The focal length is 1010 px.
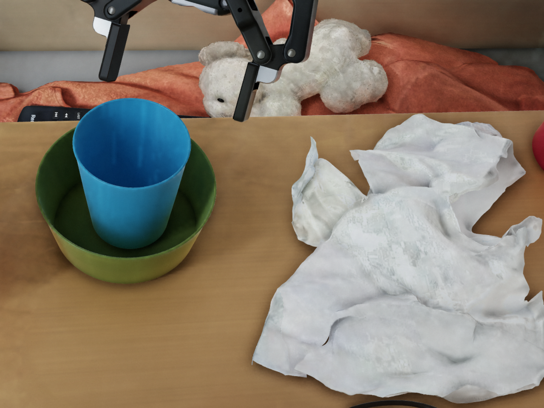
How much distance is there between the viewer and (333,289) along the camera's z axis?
67.9cm

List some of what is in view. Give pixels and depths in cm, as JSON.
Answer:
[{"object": "black cable", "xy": [385, 403], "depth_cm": 64.9}, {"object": "blue cup", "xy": [126, 196], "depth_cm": 63.1}, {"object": "white crumpled sheets", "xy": [421, 228], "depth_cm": 69.0}]

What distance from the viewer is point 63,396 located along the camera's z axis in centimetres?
63.2

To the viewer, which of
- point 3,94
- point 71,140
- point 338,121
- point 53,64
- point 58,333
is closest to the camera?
point 58,333

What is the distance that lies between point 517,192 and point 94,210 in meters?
0.327

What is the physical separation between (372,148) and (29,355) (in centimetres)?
30.6

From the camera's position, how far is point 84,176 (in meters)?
0.638

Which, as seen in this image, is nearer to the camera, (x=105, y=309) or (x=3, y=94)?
(x=105, y=309)

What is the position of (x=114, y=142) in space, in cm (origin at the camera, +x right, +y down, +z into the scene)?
(-10.7, -4.2, 69.0)

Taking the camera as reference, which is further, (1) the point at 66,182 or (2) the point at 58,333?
(1) the point at 66,182

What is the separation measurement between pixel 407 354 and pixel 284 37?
0.476 metres

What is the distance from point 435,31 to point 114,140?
0.577m

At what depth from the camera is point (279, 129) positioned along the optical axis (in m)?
0.784

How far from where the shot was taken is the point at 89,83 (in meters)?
1.050

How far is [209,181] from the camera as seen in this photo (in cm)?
69.6

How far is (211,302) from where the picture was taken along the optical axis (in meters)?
0.686

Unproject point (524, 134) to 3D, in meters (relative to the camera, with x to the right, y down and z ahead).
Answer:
(0.203, -0.056, 0.815)

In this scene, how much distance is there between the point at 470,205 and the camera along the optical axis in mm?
751
